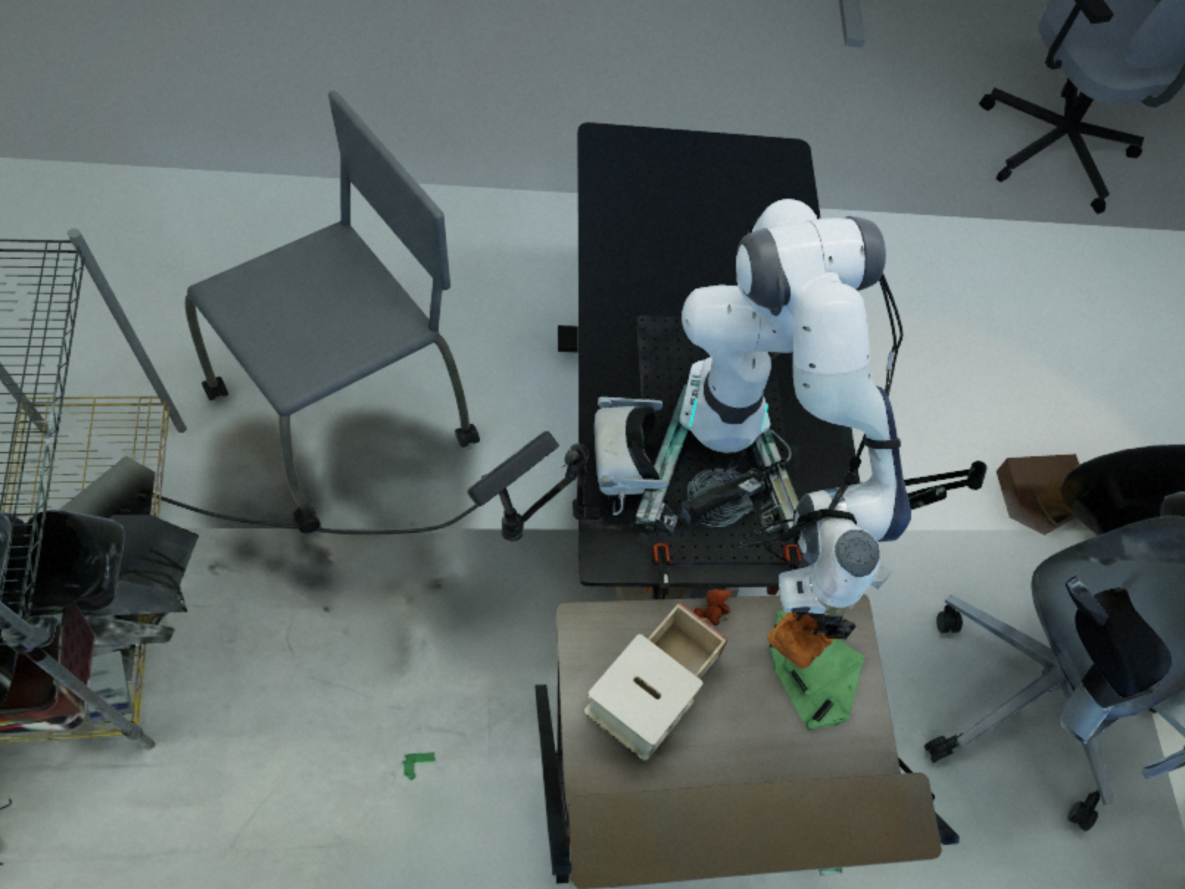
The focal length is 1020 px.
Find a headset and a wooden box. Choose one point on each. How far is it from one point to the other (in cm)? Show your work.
Headset: pixel (620, 465), depth ≈ 190.7 cm
Wooden box: pixel (664, 686), depth ≈ 179.5 cm
Gap in the image plane ≈ 41.2 cm
Depth gap = 190.7 - 179.5 = 11.2 cm
Distance = √(gap in the image plane² + depth gap²) = √(41.2² + 11.2²) = 42.7 cm
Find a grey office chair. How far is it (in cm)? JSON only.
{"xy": [1150, 613], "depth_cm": 235.8}
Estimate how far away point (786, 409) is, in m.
2.204
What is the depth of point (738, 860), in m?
1.676
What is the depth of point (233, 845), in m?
2.331
